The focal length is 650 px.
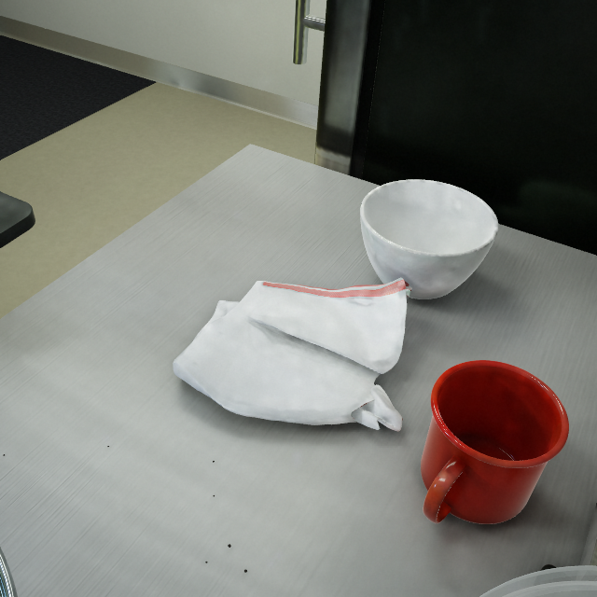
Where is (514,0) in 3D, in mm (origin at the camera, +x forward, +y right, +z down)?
(682, 226, -312)

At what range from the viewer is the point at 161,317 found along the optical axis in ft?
2.00

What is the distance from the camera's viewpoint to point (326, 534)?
0.45m

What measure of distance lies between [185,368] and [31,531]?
0.514ft

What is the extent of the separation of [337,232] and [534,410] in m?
0.33

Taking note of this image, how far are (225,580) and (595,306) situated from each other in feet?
1.46

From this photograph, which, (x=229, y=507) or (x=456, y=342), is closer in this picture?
(x=229, y=507)

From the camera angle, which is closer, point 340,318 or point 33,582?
point 33,582

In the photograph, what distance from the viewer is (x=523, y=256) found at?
0.71m

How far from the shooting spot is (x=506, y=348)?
0.60 m

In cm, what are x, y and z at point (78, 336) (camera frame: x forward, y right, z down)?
(58.6, -19.7, 3.4)

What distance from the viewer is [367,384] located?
1.761ft

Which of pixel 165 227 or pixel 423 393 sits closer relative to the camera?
pixel 423 393

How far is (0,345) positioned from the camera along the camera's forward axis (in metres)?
0.57

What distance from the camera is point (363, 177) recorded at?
0.90m

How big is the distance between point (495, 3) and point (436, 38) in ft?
0.25

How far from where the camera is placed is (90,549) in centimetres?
43.4
